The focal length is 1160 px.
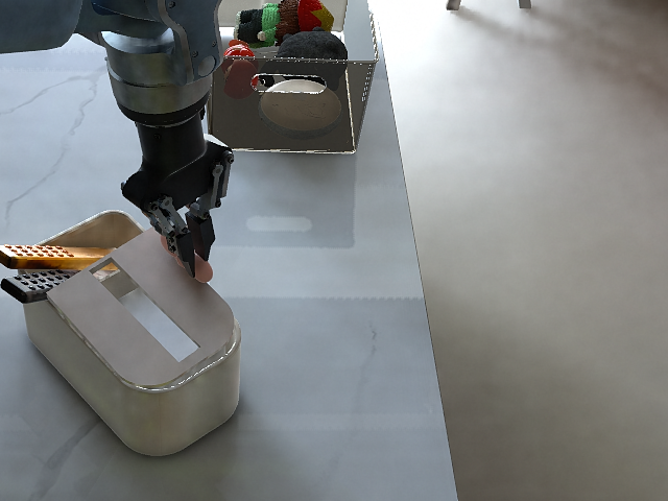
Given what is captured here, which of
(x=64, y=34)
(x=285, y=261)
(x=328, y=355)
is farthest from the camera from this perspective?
(x=285, y=261)

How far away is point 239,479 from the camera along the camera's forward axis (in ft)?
3.441

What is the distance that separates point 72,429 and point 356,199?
432 millimetres

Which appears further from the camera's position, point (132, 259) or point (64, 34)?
point (132, 259)

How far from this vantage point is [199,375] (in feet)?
3.316

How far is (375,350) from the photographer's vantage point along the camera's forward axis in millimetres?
1171

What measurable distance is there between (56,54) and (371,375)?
2.070ft

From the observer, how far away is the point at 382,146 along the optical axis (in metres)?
1.401

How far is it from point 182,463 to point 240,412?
0.079 m

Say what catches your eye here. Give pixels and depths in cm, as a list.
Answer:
- orange remote control (63, 255): 107.9 cm
- slotted plate (152, 367): 95.3 cm

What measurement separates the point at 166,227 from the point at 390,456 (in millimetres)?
324

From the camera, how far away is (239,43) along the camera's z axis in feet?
4.801

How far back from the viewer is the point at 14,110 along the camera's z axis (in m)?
1.391

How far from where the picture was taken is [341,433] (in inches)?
43.08

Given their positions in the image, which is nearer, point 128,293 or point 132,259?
point 132,259

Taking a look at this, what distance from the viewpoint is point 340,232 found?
1.289m

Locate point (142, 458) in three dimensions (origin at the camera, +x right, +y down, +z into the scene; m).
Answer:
(-0.174, 0.190, 1.056)

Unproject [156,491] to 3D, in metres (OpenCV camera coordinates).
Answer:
(-0.159, 0.214, 1.033)
